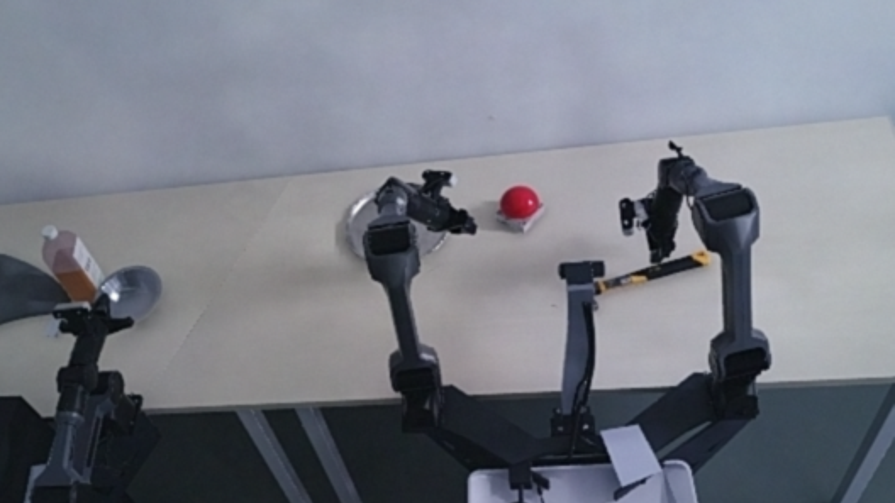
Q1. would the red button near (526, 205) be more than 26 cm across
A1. no

